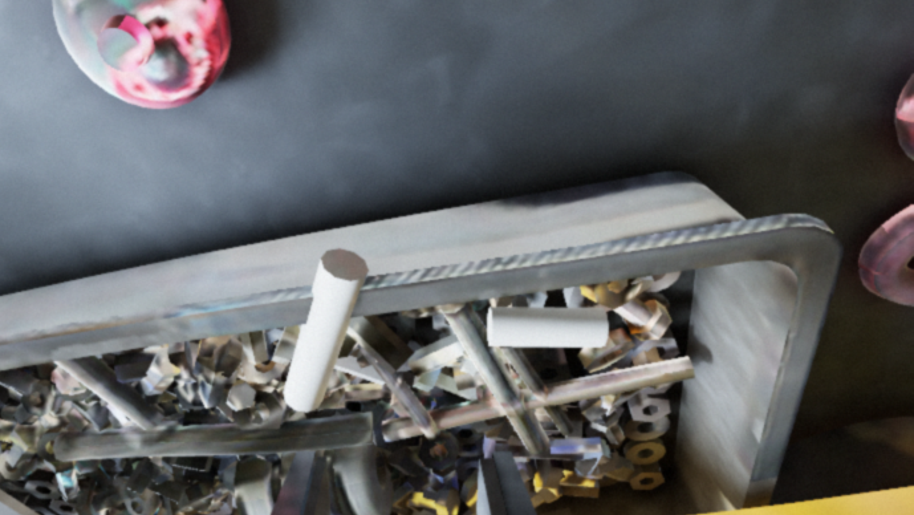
Question: Relative to the gripper's current aim, how far over and up or down is the white chalk stick at pixel (x=336, y=304), in meters?
Answer: 0.017 metres to the left and 0.030 metres up.

Question: How do I reposition the tool tip sideways and up or down so it's aimed at the round disc, in meters?
Answer: 0.057 metres to the left and 0.095 metres up.

Question: If you want to line up with the long metal bar at pixel (x=236, y=443), is it a left or a right move?
Answer: Left.

Question: What's the image-vertical offset of the surface at (x=158, y=71) from the gripper's line in the wrist camera, in meters?
Answer: 0.086 metres up.

Question: Measure the sideways offset of the surface at (x=158, y=71) from the jaws. (Unit: meters)
Answer: 0.061 metres to the left.

